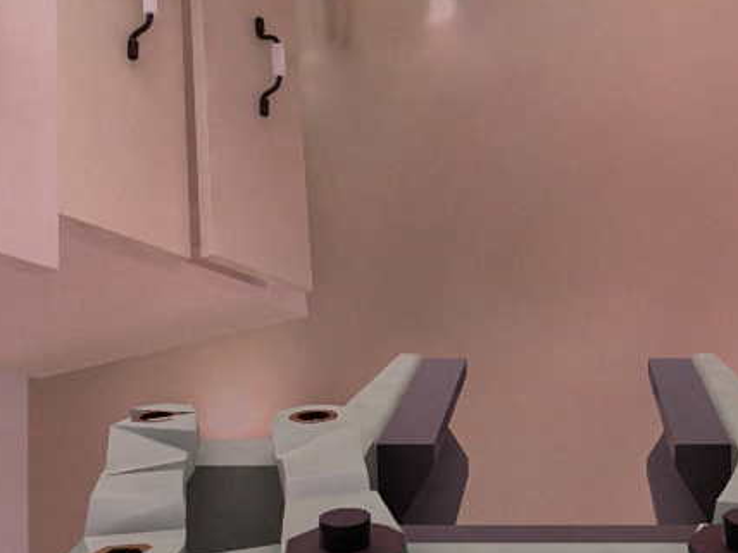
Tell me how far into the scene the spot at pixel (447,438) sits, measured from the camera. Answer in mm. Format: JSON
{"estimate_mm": 193}
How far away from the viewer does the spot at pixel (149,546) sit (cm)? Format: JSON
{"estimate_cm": 10.3}
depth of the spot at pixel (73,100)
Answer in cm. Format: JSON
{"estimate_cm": 99.1}
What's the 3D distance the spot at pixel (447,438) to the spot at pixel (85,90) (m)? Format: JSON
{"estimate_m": 0.870}
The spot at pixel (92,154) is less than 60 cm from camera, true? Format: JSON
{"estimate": false}
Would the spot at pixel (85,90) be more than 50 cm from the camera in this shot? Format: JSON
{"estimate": true}
